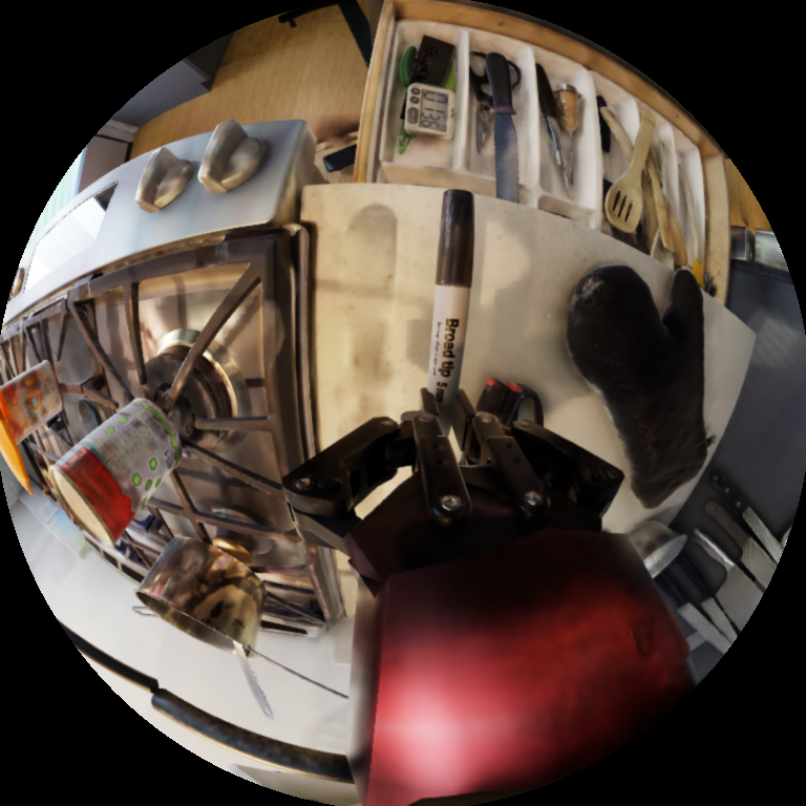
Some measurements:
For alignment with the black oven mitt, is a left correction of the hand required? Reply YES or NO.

NO.

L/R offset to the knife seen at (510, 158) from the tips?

104 mm to the right.

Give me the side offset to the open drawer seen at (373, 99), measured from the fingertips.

50 mm to the left.

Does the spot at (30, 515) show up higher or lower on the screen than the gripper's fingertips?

Lower.

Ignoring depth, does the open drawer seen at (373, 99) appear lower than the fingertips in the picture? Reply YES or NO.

NO.

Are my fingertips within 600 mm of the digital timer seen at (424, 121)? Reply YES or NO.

YES.

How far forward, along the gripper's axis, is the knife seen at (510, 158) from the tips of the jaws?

158 mm.

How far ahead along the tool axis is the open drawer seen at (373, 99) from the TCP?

118 mm.

